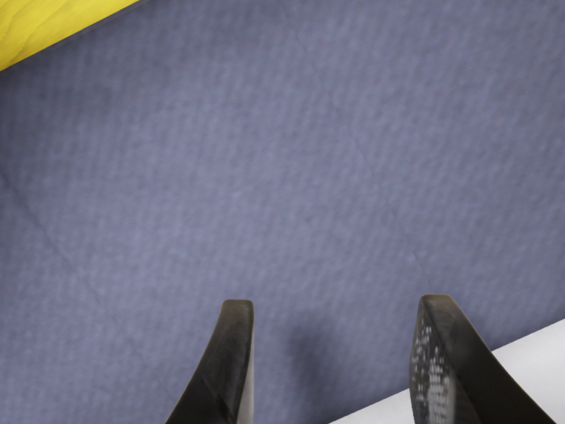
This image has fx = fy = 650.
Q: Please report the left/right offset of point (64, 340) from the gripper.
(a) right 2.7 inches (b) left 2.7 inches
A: (b)
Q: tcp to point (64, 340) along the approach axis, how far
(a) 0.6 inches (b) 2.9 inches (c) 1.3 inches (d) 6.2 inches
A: (c)
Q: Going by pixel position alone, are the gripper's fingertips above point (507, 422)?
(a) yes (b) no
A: (a)
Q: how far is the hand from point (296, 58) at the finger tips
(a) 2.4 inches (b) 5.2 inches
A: (a)
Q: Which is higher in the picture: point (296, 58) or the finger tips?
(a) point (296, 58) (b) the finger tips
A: (a)
